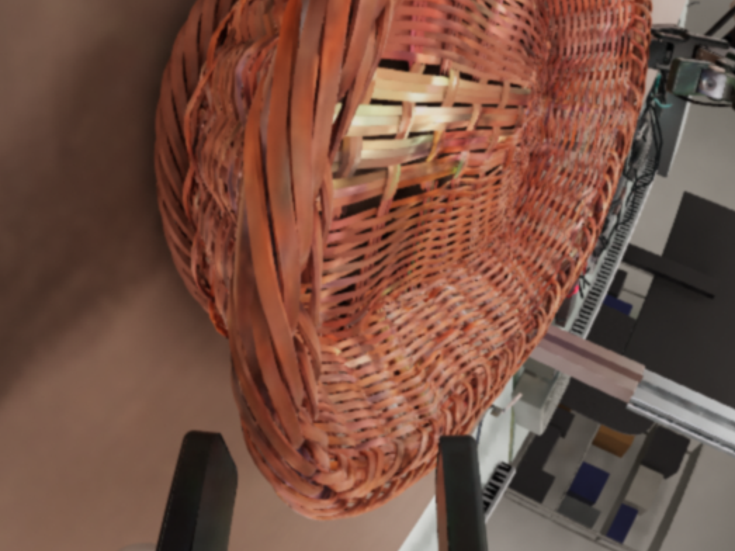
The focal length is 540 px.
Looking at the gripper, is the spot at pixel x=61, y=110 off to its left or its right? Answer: Left.
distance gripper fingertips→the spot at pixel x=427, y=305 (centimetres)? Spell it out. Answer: Sixteen centimetres.
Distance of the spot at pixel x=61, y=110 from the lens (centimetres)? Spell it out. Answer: Ten centimetres.
